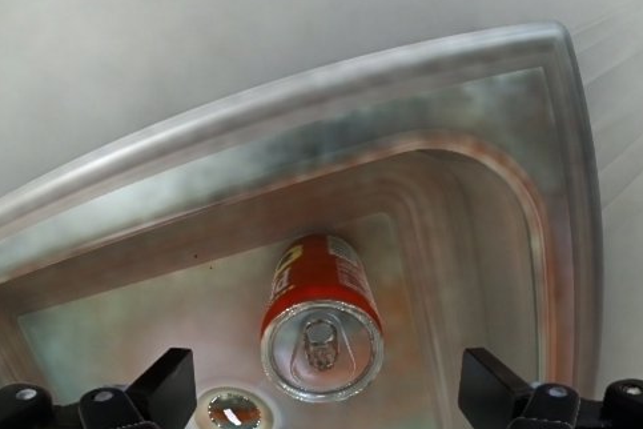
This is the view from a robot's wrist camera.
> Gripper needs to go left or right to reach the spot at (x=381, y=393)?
Right
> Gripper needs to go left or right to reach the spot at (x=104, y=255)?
Left
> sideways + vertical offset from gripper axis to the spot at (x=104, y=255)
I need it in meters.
Left by 0.150 m, up by 0.024 m
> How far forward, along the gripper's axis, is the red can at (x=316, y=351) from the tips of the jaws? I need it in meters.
0.033 m
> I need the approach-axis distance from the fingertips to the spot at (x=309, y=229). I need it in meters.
0.128 m
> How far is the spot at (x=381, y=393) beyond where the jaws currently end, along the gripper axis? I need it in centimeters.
15.5 cm
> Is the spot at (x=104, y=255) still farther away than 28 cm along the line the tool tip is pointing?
Nope
